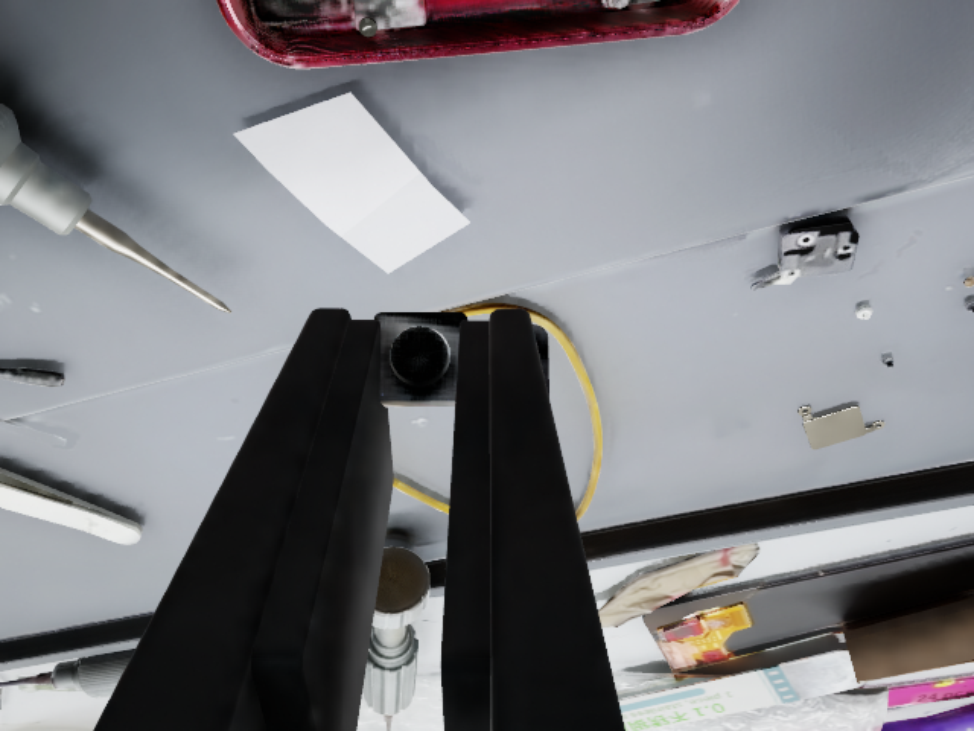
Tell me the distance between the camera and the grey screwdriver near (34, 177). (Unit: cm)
Around 10.7 centimeters
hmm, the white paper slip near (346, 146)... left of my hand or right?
Left
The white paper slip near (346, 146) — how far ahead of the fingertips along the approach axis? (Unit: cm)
Around 4.2 centimeters
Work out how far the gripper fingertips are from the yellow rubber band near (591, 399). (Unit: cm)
Around 7.2 centimeters
